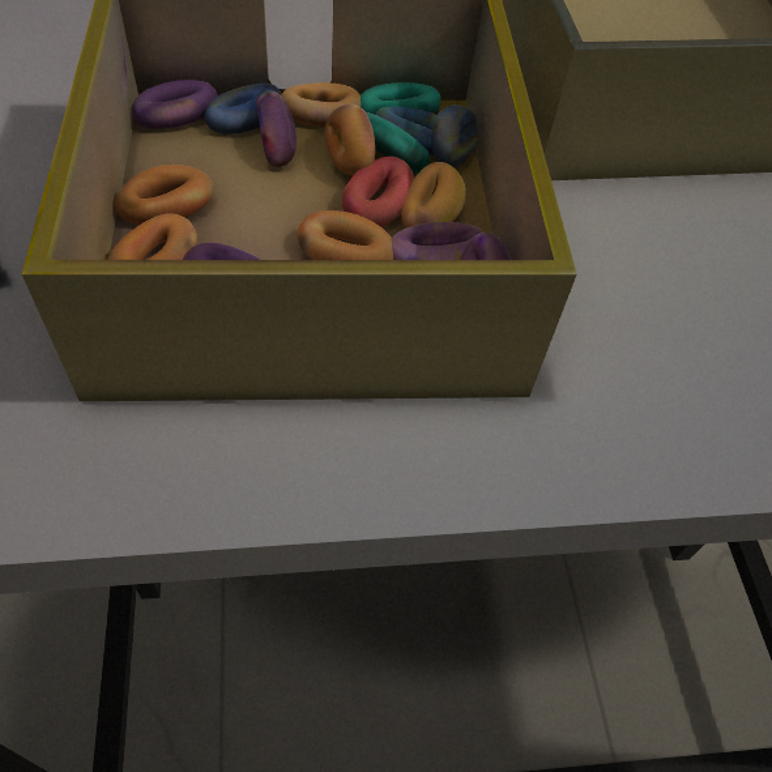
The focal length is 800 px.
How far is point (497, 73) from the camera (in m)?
0.22
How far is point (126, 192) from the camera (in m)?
0.22
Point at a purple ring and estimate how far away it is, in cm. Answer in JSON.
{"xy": [173, 112], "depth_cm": 24.6}
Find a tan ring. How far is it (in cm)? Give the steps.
Location: (446, 205)
Edge pixels: (406, 197), (464, 188)
Size in the image = sqrt((464 - 406)^2 + (197 - 188)^2) = 59 px
Real size: about 1.8 cm
Depth = focal length * real size / size in the image = 800 * 1.8 / 59 = 24.4 cm
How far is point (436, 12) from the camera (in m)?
0.24
